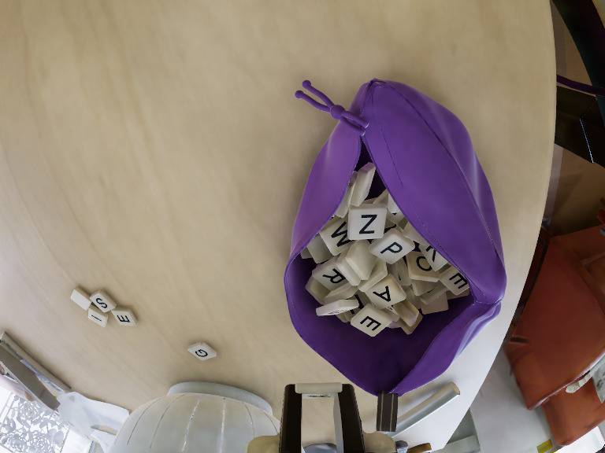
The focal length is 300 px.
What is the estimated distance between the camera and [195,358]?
0.799 feet

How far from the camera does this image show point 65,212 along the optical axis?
0.533ft

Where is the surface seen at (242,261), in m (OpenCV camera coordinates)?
(-0.038, 0.022, 0.185)

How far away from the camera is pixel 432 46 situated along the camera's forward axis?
0.390 ft

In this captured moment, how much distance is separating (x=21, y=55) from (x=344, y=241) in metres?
0.239

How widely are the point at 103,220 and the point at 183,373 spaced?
18.2 centimetres

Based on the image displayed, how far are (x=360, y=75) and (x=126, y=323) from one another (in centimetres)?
25.2

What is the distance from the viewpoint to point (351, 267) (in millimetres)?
157

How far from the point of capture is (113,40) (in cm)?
11.1

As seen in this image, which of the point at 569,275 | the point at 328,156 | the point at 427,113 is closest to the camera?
the point at 427,113

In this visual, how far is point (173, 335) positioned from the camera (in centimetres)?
22.6

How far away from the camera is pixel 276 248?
180 millimetres

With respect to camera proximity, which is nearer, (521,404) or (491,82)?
(491,82)

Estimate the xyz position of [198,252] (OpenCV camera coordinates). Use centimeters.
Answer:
(-6.6, 1.7, 18.1)

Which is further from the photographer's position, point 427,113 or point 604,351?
point 604,351

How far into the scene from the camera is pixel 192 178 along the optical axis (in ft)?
0.507

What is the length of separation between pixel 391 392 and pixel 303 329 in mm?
78

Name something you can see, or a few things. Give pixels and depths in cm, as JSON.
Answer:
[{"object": "tile", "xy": [387, 247], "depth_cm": 15.4}, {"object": "paper towel", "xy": [94, 411], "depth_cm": 35.9}, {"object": "silver floral napkin holder", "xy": [58, 440], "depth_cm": 36.2}]
